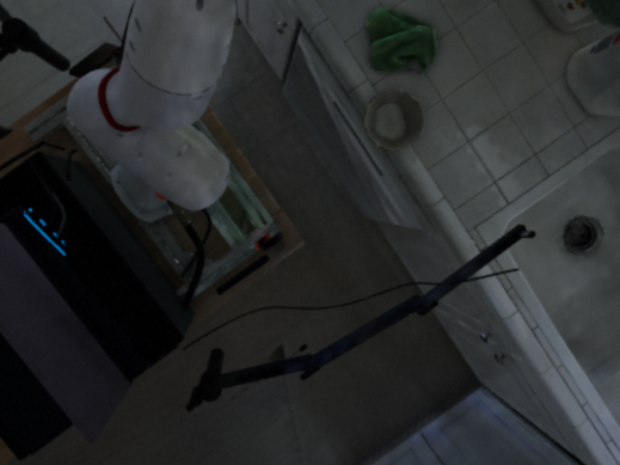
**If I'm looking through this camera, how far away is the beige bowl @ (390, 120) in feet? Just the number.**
3.6

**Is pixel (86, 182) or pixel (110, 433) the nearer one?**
pixel (86, 182)

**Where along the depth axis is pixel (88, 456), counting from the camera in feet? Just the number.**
6.6

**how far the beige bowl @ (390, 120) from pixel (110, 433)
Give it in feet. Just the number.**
5.6

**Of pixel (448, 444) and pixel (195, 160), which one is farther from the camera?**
pixel (448, 444)

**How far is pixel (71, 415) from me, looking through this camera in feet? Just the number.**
2.1

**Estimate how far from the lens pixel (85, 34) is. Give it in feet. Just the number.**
6.2

